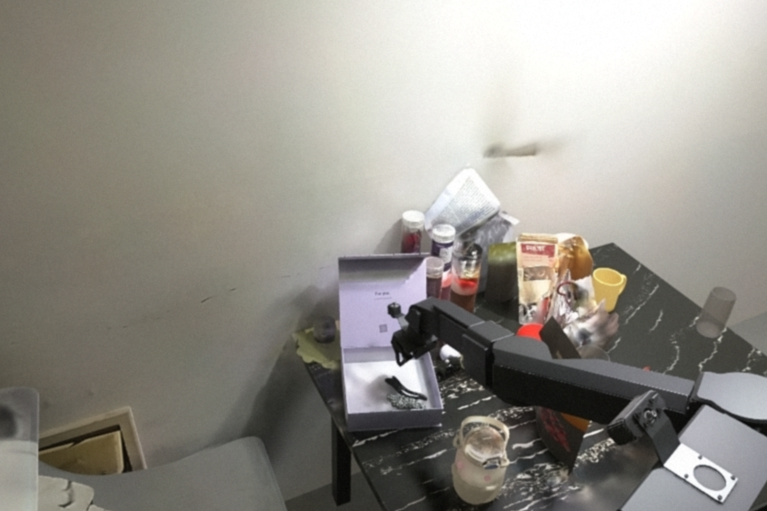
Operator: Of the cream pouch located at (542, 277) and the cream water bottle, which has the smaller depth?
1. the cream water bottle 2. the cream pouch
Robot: 1. the cream water bottle
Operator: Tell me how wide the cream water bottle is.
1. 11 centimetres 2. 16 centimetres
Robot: 1. 11 centimetres
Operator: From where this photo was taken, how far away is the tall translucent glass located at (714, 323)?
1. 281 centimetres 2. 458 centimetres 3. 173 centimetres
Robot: 3. 173 centimetres
